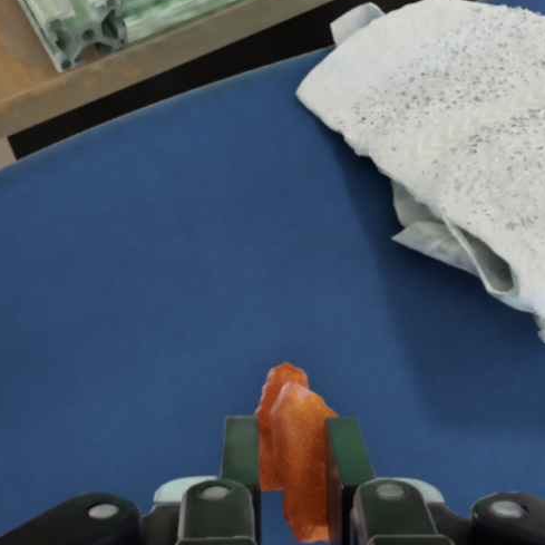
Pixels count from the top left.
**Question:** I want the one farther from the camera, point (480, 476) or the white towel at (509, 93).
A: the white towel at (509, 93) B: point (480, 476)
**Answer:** A

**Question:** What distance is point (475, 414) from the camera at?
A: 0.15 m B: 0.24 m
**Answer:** B

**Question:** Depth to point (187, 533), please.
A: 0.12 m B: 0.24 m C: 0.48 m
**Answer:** A

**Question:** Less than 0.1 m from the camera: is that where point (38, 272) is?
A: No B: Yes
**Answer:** A

